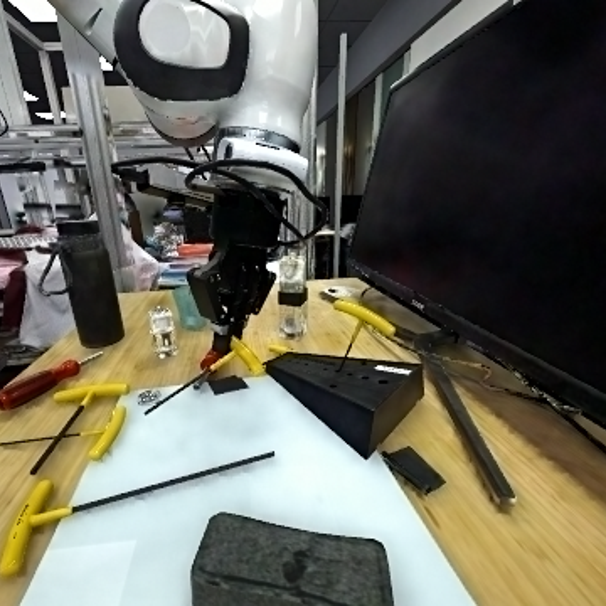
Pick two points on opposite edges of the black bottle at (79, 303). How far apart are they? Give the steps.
Real span ≈ 20.9 cm
Edges: (66, 235), (89, 348)
Span in pixels = √((89 - 66)² + (348 - 235)²) = 115 px
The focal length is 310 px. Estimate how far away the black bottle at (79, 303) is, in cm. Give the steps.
Distance from the camera = focal length × real span / span in pixels = 310 × 20.9 / 115 = 56.3 cm
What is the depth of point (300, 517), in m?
0.26
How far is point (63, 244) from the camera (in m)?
0.52
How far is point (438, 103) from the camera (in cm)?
54.7
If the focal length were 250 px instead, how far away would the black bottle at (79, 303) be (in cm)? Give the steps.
Distance from the camera = focal length × real span / span in pixels = 250 × 20.9 / 115 = 45.4 cm
